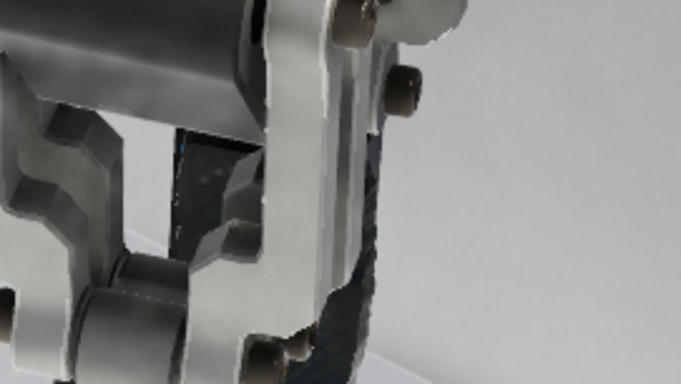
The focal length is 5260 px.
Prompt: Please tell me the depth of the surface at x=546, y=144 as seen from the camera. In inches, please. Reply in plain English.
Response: The camera is separated from the surface at x=546, y=144 by 23.8 in.

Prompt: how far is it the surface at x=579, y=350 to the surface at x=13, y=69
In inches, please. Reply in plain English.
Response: A string stretched from the surface at x=579, y=350 to the surface at x=13, y=69 would measure 5.8 in.

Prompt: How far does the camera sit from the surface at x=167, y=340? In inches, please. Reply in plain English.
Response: The range from the camera to the surface at x=167, y=340 is 19.6 in.

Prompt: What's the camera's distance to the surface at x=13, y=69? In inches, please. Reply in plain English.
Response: The camera sees the surface at x=13, y=69 at a depth of 19.1 in.

